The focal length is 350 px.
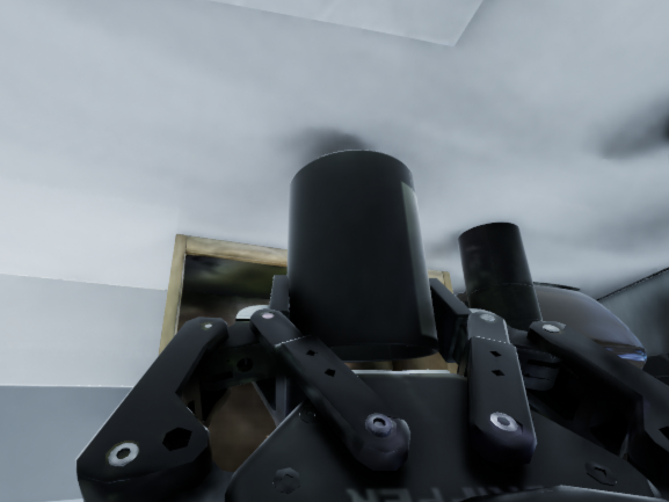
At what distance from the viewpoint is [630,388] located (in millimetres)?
95

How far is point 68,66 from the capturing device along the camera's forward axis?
0.426 feet

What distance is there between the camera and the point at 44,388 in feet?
1.024

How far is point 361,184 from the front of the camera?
0.146 meters

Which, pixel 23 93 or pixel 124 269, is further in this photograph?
pixel 124 269

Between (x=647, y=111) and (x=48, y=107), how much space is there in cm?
26.5

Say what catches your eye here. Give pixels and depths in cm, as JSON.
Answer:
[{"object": "black canister", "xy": [385, 278], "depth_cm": 13.1}]

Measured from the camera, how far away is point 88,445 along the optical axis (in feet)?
0.204

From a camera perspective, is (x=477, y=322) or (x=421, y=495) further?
(x=477, y=322)

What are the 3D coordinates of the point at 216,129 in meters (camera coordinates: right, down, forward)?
(-0.057, -0.057, 0.164)

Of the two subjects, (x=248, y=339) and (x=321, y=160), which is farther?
(x=321, y=160)

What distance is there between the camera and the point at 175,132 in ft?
0.540

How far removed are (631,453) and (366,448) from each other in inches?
2.53

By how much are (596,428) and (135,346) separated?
37.4 centimetres

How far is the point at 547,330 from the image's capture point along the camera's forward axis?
0.120 meters

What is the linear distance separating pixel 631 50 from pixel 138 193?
0.241 metres

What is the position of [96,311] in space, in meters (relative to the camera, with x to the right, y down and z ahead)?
(-0.247, 0.063, 0.341)

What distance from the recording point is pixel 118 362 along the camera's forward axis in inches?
13.08
